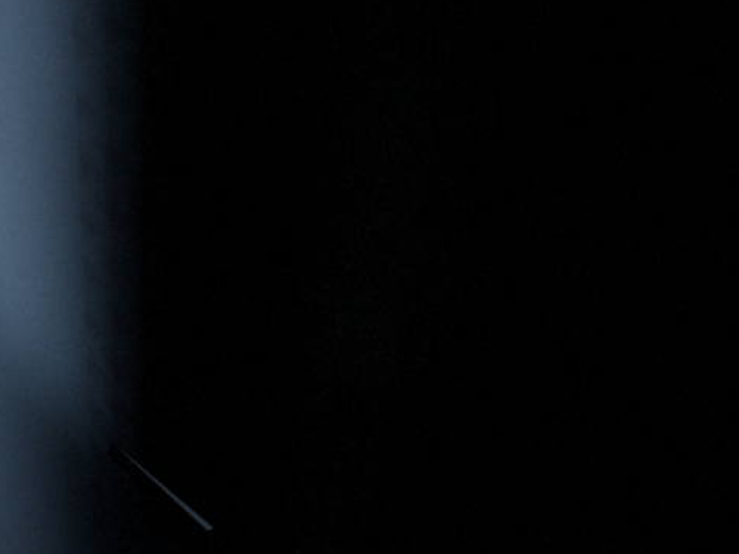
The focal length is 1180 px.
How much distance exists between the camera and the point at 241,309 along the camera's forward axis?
54.08 inches

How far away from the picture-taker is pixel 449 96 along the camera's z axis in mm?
1022

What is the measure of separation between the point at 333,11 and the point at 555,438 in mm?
448

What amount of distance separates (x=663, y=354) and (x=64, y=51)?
2.567ft

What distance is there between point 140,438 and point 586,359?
2.743 feet

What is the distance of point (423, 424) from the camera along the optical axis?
124.9cm

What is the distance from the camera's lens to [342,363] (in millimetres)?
1294

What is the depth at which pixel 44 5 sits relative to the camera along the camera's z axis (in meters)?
1.356

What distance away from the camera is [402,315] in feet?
3.909

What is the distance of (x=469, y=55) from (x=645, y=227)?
0.660 ft

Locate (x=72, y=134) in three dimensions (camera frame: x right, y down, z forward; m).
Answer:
(-0.369, -0.177, 1.442)

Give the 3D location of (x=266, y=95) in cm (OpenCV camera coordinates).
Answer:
(-10.4, -18.1, 117.4)

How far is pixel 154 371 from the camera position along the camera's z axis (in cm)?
157.5

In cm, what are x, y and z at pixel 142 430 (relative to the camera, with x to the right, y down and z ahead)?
(-32.7, 22.1, 167.6)

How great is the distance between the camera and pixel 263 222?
4.172 feet

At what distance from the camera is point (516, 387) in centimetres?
113.2

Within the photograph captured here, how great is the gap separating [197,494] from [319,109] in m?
0.724

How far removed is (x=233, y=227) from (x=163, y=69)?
189 mm
